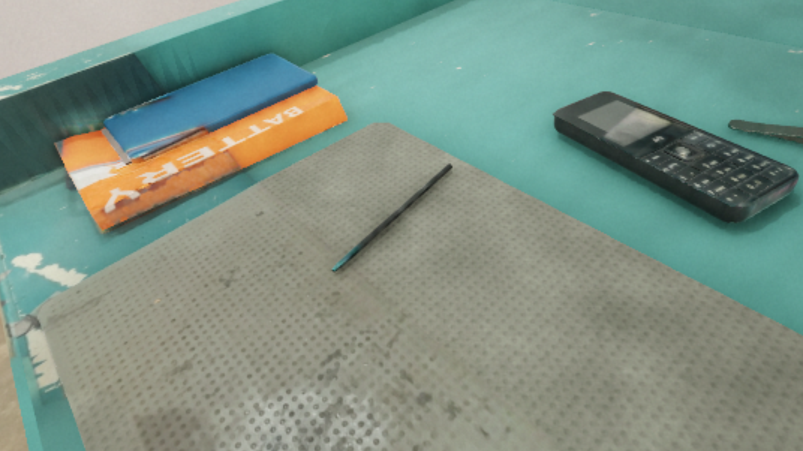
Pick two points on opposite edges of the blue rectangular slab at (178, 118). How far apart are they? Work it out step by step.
True span ≈ 16.0 cm
Edge pixels: (112, 145), (302, 69)
Span in pixels = √((302 - 112)² + (145 - 69)²) = 205 px
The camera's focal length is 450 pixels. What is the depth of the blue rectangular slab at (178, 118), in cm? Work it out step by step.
Distance from the camera = focal length × true span / span in pixels = 450 × 16.0 / 205 = 35.1 cm
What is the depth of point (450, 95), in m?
0.38
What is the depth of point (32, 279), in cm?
27.1
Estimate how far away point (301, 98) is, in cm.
36.4
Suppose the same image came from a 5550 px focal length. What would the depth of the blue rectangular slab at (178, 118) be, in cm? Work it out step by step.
Distance from the camera = focal length × true span / span in pixels = 5550 × 16.0 / 205 = 433.2 cm
